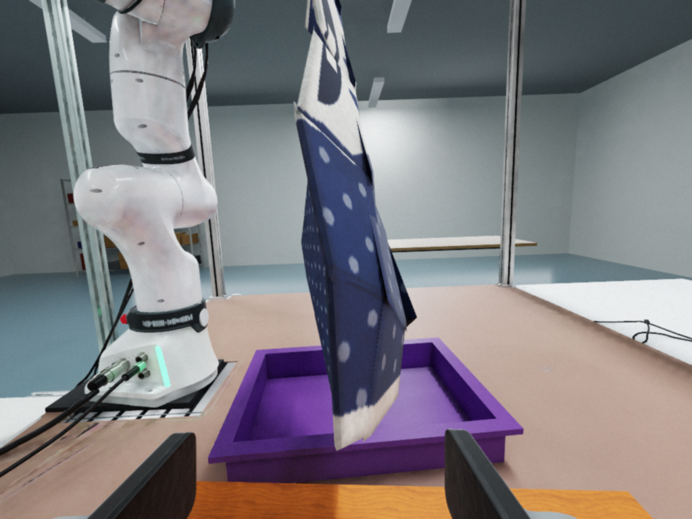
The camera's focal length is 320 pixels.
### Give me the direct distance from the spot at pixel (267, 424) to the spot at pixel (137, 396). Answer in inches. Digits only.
9.4

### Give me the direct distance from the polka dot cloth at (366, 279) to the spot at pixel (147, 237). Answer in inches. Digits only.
19.4

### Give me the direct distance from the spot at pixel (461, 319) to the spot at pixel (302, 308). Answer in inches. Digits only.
20.1

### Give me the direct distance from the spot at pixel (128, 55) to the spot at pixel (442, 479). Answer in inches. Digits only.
29.1

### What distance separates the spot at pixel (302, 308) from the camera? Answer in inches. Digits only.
43.2

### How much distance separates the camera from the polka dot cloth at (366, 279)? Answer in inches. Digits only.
6.1

